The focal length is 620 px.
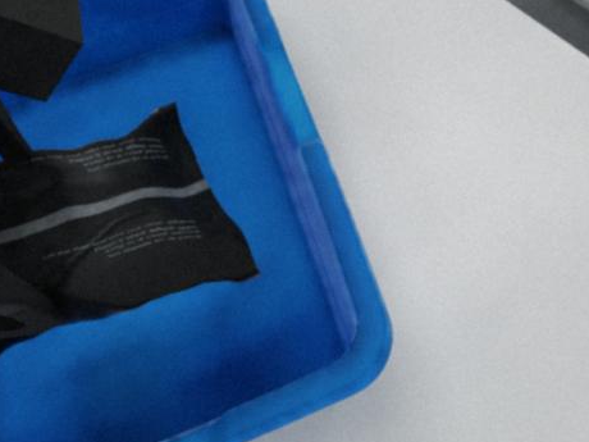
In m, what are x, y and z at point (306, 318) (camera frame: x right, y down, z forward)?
(0.009, 0.053, 0.346)

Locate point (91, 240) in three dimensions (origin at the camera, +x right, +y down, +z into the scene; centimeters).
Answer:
(-7.6, 0.7, 25.6)

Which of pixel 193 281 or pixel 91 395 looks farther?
pixel 91 395

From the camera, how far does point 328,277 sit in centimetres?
32.4

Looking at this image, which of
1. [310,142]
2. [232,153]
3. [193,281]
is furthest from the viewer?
[232,153]

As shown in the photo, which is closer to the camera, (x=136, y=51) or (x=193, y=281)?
(x=193, y=281)

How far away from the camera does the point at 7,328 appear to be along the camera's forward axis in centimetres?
25.2

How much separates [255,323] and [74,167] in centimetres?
12.9

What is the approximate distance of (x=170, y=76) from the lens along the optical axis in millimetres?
449

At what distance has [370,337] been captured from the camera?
10.03 inches

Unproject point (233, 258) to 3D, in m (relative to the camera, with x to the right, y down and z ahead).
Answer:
(-0.024, 0.016, 0.278)

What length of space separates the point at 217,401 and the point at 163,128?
143 mm

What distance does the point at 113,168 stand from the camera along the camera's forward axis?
0.910ft

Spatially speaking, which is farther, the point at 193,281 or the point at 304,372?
the point at 304,372

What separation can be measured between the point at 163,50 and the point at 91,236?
241mm

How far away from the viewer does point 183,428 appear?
13.21 inches

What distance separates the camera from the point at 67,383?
0.363 metres

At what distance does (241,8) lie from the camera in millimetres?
378

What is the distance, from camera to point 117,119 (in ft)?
1.447

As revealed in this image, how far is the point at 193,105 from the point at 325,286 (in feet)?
0.553

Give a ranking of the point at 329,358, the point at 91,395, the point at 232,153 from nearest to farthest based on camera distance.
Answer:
the point at 329,358 → the point at 91,395 → the point at 232,153

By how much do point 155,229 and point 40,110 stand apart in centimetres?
24.2

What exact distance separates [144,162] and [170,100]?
16.5cm
